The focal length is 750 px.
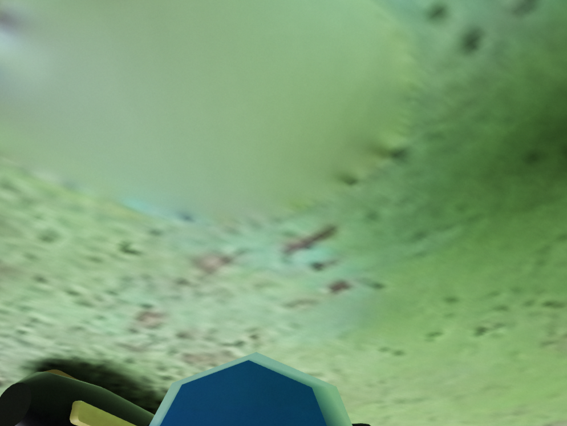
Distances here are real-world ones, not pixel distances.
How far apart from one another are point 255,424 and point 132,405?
0.14 metres

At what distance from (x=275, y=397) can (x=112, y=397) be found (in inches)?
5.33

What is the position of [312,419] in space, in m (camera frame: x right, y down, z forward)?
(0.003, 0.024, 0.088)

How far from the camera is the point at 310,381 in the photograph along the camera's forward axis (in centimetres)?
9.5

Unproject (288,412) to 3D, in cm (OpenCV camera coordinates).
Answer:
(0.1, 2.3, 8.8)

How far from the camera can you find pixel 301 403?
8.9 centimetres

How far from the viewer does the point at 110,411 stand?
207mm

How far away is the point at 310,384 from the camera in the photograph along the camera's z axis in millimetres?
92

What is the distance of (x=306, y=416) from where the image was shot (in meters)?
0.09

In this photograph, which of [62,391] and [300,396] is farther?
[62,391]

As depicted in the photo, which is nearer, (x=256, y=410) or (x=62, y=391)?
(x=256, y=410)

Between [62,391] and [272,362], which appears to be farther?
[62,391]

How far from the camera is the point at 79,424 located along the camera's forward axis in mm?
195

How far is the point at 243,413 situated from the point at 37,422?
121 mm

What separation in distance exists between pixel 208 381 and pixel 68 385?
122mm

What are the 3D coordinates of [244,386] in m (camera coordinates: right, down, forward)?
(-0.005, 0.021, 0.090)

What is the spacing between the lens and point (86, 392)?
204 millimetres

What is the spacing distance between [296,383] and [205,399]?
1.1cm

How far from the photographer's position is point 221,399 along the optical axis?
0.09 meters

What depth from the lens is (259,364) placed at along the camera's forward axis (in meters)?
0.09
